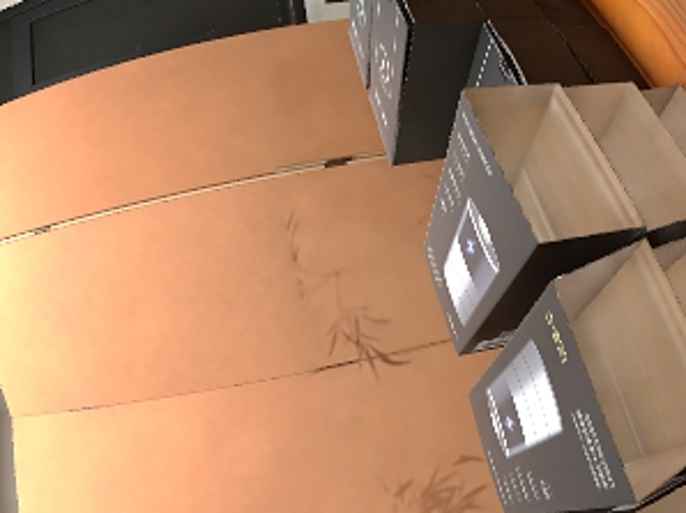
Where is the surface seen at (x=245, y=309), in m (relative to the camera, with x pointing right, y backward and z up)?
(-0.196, -0.903, -0.105)

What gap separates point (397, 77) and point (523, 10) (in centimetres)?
12.1

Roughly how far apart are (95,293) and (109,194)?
8.20 inches

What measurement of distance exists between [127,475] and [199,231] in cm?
53.7

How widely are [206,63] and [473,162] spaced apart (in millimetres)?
936

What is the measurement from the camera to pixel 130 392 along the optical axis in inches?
34.99

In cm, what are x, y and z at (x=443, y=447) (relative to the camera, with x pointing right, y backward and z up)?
(19.4, -84.1, -37.9)

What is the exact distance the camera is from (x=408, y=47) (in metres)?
0.323

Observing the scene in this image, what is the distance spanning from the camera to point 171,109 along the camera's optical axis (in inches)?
37.21

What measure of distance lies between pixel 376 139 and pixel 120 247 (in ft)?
1.880

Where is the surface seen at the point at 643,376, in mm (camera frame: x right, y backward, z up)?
(158, -200, -63)

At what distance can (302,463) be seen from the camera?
83.6 cm

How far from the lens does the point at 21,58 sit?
1293 mm

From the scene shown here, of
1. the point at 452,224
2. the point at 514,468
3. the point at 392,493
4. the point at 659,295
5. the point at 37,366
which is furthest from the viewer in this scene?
the point at 37,366

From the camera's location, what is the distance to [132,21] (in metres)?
1.344

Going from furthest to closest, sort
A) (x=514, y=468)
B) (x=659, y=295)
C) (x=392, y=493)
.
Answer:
(x=392, y=493) > (x=514, y=468) > (x=659, y=295)

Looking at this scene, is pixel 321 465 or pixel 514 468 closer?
pixel 514 468

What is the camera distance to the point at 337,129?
3.052 ft

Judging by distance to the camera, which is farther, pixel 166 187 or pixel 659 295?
pixel 166 187

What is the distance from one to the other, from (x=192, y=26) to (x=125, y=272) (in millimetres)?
950

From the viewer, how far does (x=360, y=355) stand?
0.927 meters

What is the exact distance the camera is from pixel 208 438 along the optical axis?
2.822ft
